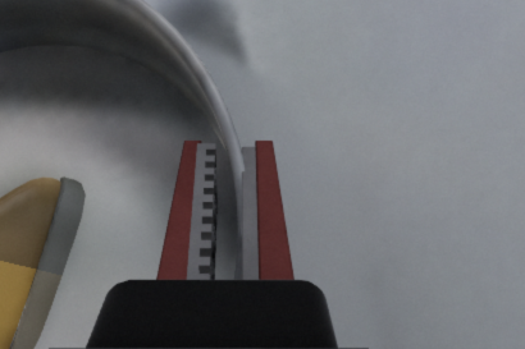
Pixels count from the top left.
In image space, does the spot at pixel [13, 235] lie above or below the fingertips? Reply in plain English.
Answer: In the image, the spot at pixel [13, 235] is below the fingertips.
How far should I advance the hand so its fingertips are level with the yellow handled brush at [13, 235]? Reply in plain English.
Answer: 0.013 m more.
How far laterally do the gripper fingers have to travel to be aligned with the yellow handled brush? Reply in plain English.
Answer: Roughly 0.060 m to the left for the yellow handled brush.
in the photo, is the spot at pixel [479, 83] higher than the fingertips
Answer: Yes.
